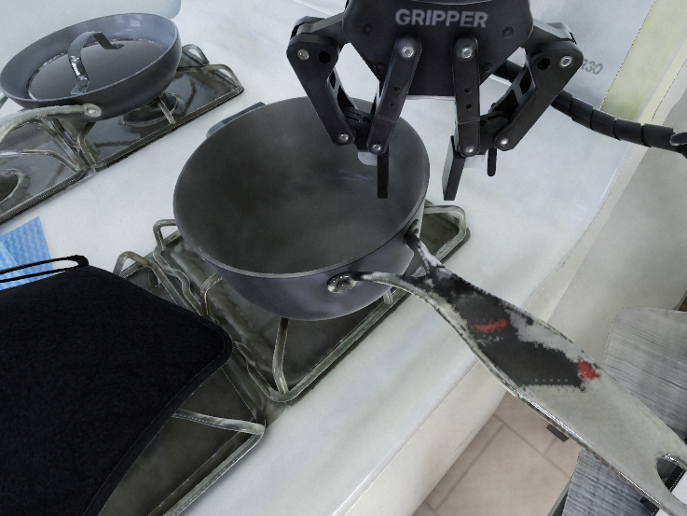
The grey frying pan at (92,110) — depth? Give it in inches.
17.9 in.
From the viewpoint of this shot, is the saucepan at (317,260) under 9 in away? True or false?
False.
Camera-to-burner grate at (280,341) range? Give it in inches.
11.1 in.
Which of the spot at (133,134) or the spot at (397,347) is the shorter distance from the camera?
The spot at (397,347).
what is distance of the spot at (368,357) to the camera
Give it in inches.
11.9 in.
i need the depth for the spot at (264,261)
Give it in inches.
12.7 in.
Compute the depth of the spot at (524,122) in camera coordinates. Give it in inches.
7.7 in.
